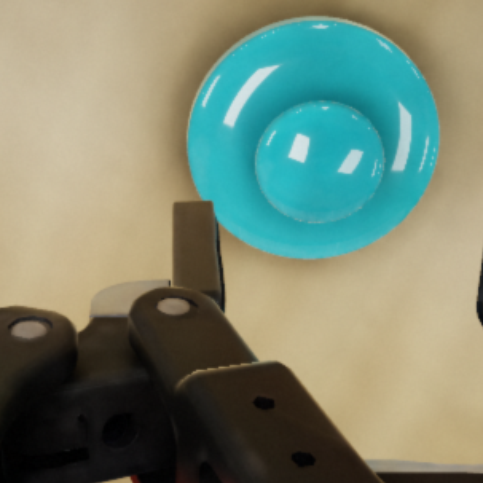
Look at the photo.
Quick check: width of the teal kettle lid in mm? 56 mm
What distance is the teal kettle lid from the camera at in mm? 199 mm
